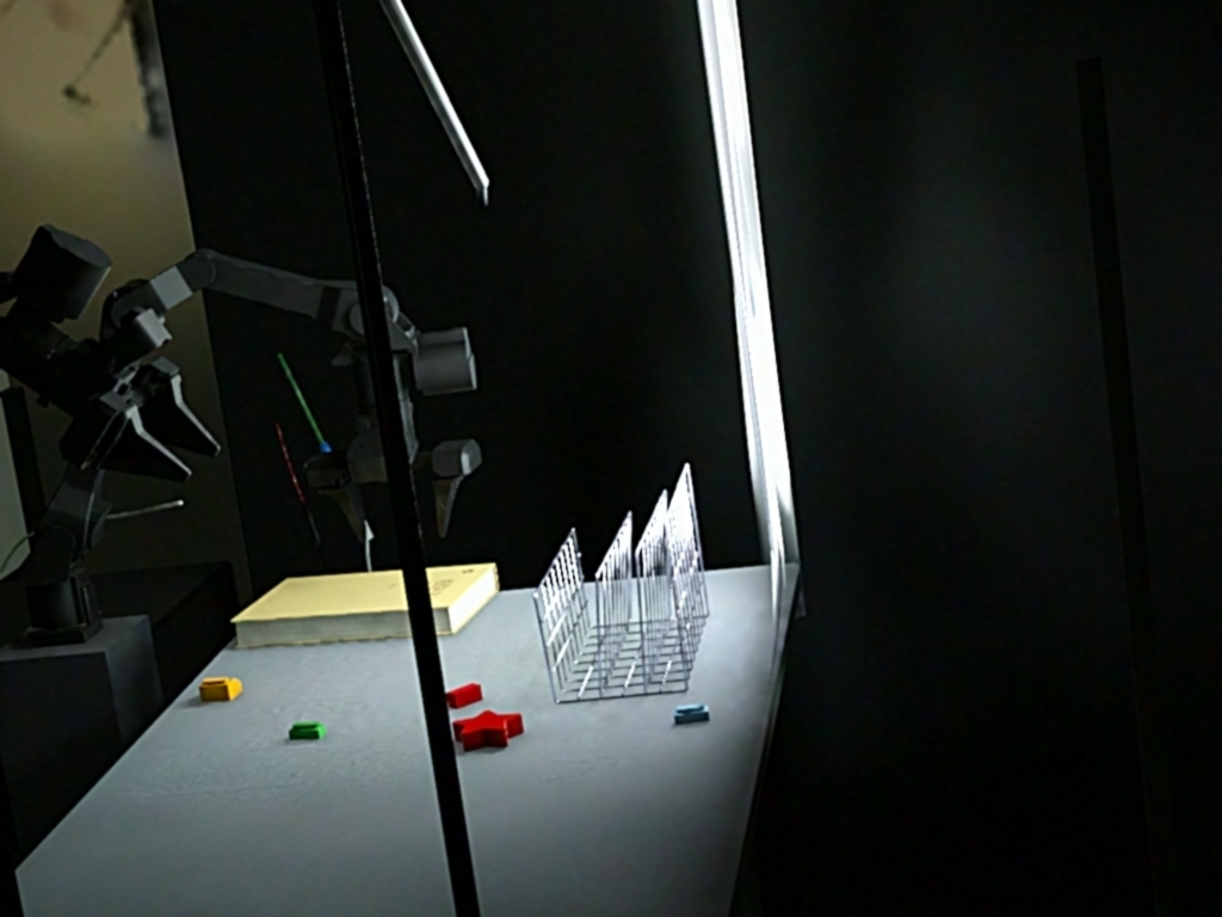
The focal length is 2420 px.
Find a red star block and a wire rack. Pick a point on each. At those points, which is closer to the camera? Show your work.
Red star block: at (486, 730), depth ≈ 208.3 cm
Wire rack: at (691, 570), depth ≈ 231.5 cm
Compare the depths: 208.3 < 231.5
Closer to the camera: red star block
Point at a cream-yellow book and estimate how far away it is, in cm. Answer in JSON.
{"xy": [332, 615], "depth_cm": 249.1}
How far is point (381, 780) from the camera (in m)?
2.040
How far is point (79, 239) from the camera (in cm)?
207.6
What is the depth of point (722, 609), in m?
2.419
